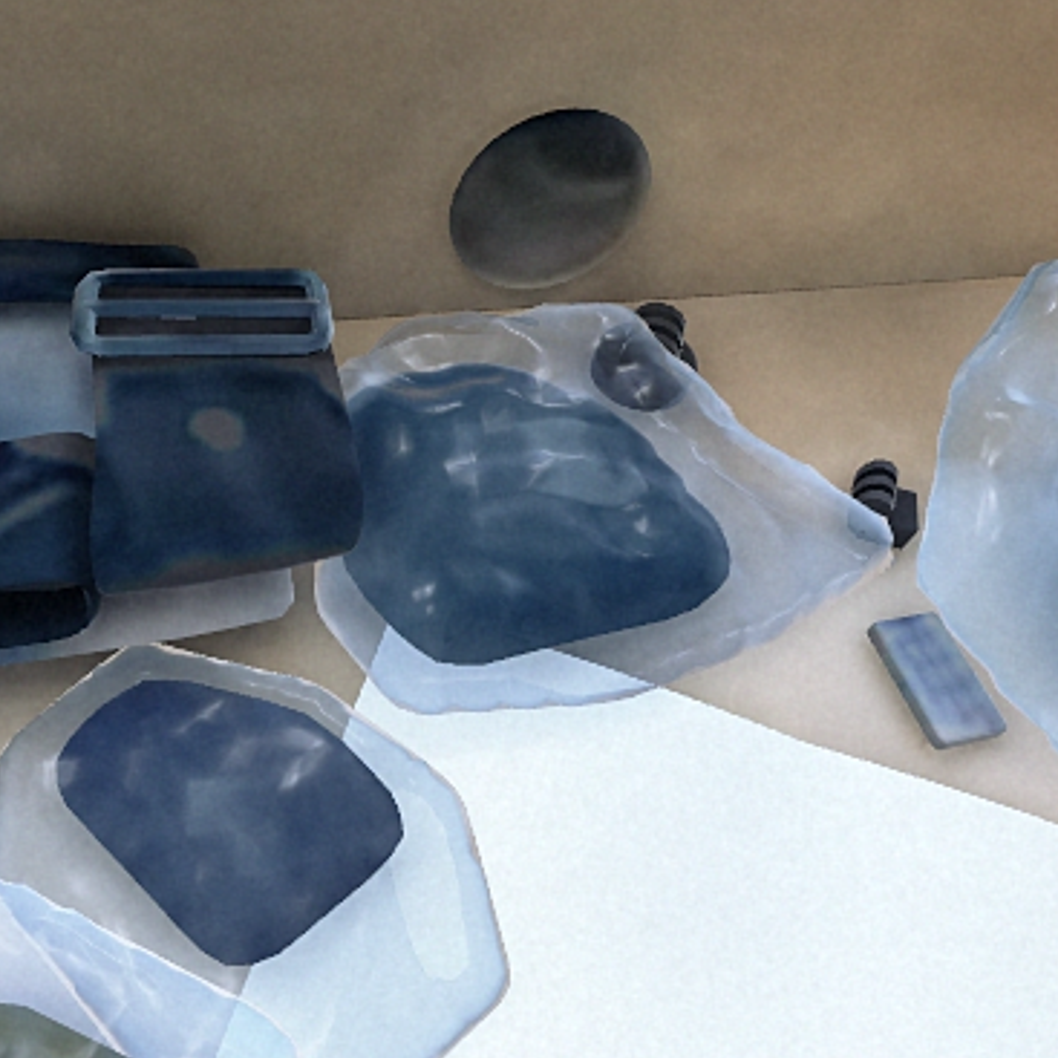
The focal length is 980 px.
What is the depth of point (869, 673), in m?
0.23
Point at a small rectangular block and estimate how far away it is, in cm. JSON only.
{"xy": [923, 681], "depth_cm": 22.9}
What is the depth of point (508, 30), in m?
0.21
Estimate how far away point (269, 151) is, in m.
0.22
